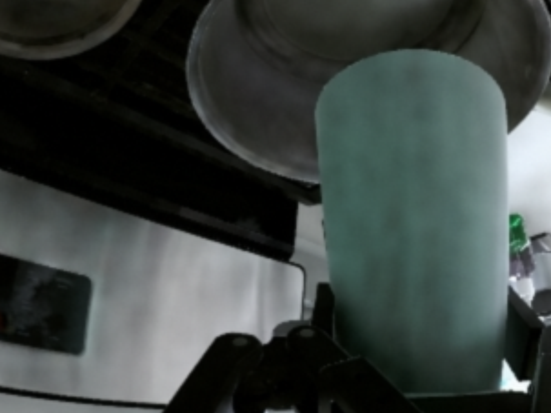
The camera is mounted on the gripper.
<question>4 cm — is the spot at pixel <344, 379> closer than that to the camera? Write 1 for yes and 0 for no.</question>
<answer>0</answer>
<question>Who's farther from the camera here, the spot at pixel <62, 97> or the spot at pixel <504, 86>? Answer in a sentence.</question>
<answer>It would be the spot at pixel <62, 97>.</answer>
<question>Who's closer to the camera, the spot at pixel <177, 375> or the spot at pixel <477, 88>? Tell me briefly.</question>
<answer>Going with the spot at pixel <477, 88>.</answer>
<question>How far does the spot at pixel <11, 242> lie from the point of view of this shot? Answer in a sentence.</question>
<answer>The spot at pixel <11, 242> sits about 29 cm away.</answer>
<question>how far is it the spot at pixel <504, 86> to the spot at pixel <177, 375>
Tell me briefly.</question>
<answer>About 36 cm.</answer>
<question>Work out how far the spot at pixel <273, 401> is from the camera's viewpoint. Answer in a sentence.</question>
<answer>It's about 11 cm away.</answer>
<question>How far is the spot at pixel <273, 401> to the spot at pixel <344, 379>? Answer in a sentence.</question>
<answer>The distance is about 3 cm.</answer>
